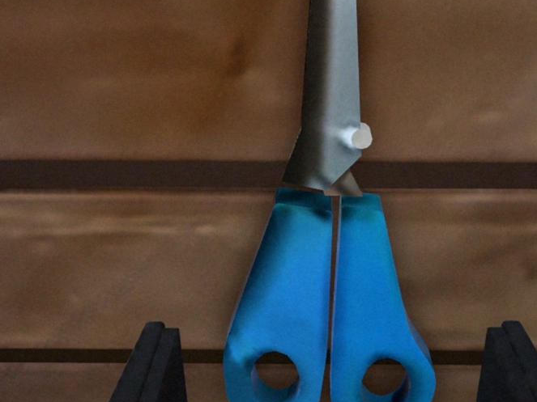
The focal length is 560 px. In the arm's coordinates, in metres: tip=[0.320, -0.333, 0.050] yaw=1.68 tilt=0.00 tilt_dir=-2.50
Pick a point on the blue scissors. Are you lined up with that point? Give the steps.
Blue scissors: at (279, 319)
Spot straight below the gripper: (329, 285)
Gap right in the image ≈ -0.013 m
Gap up in the image ≈ -0.011 m
Image right, in the arm's axes = (cos(yaw), sin(yaw)) = (cos(1.68), sin(1.68)) = (-0.109, 0.994)
Image up, in the arm's axes = (-sin(yaw), cos(yaw)) = (-0.994, -0.109)
Move = gap right × image right + gap up × image up = -0.013 × (-0.109, 0.994) + (-0.011) × (-0.994, -0.109) = (0.012, -0.012) m
Goal = tip + move = (0.320, -0.333) + (0.012, -0.012) = (0.332, -0.345) m
Distance to move = √(0.012² + (-0.012)²) = 0.017 m
Lined up (within 0.02 m)? 0.017 < 0.02, so yes
